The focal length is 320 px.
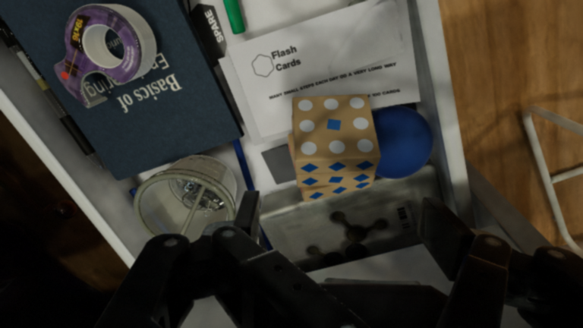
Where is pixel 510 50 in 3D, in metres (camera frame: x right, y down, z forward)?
(0.500, -0.259, 0.724)

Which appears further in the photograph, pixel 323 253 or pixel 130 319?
pixel 323 253

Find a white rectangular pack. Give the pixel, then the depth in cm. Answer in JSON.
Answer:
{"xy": [266, 74], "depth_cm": 24.6}

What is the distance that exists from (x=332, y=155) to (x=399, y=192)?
0.108m

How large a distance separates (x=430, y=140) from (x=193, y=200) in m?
0.230

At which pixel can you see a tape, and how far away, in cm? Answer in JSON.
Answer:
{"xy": [74, 71], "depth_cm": 22.7}

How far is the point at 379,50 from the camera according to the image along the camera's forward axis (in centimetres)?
22.4

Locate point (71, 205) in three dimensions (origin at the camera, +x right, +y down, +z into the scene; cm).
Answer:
(-65.7, 12.4, 94.9)

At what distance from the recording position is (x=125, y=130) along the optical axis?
0.898 feet

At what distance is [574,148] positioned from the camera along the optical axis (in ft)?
2.712

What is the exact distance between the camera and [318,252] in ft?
1.046

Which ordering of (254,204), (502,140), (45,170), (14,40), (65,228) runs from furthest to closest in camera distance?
(65,228)
(45,170)
(502,140)
(14,40)
(254,204)

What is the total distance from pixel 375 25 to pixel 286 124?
0.100 meters

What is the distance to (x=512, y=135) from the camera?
81.8 centimetres

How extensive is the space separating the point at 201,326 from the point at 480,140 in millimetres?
830

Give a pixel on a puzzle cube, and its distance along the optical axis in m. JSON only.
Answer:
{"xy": [347, 164], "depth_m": 0.211}

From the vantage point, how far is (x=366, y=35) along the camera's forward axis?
0.728 ft

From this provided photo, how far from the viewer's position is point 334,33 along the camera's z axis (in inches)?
9.04

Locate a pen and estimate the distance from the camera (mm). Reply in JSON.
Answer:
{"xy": [40, 83], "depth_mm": 258}

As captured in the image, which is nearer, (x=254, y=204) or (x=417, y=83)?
(x=254, y=204)

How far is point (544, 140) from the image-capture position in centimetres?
82.1
